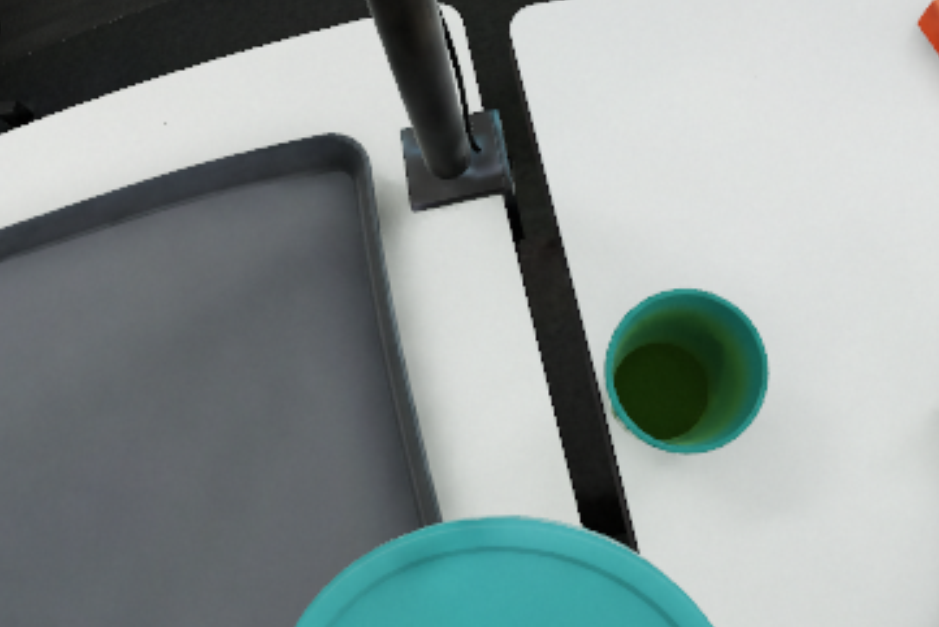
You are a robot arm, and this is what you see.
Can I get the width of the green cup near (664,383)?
67 millimeters

